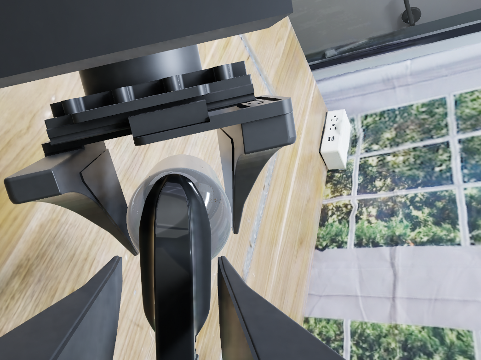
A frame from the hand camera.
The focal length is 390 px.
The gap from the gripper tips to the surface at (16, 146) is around 23.3 cm.
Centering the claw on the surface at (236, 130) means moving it 2.7 cm right and 5.3 cm up.
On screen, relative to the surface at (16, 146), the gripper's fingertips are lower.
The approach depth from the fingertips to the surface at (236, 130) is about 1.6 cm.
